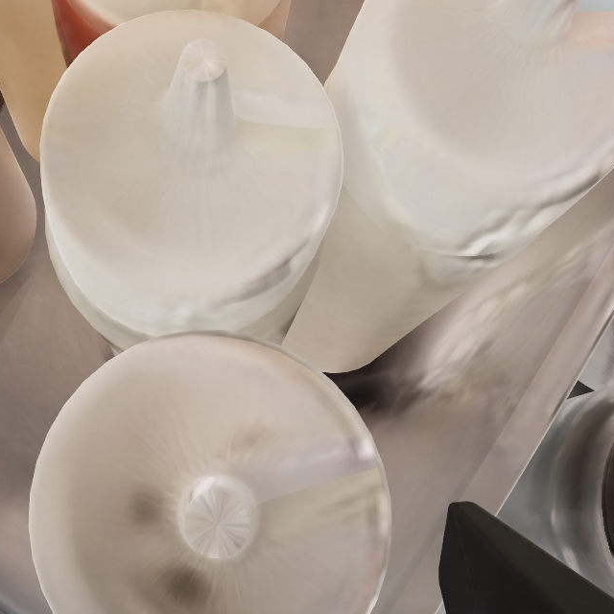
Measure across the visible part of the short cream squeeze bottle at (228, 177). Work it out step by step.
Actual size ~ 4.4 cm
Opposite edges: (42, 190), (343, 169)
Size in pixels = sqrt((343 - 42)**2 + (190 - 169)**2) = 302 px
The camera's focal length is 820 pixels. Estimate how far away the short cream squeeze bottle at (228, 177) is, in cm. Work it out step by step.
Depth = focal length * actual size / size in pixels = 820 * 4.4 / 302 = 11.9 cm
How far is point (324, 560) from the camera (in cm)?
10.1
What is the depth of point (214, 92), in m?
0.100
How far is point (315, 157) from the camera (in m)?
0.120
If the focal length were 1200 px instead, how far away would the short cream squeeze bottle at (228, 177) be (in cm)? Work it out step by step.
Depth = focal length * actual size / size in pixels = 1200 * 4.4 / 302 = 17.5 cm
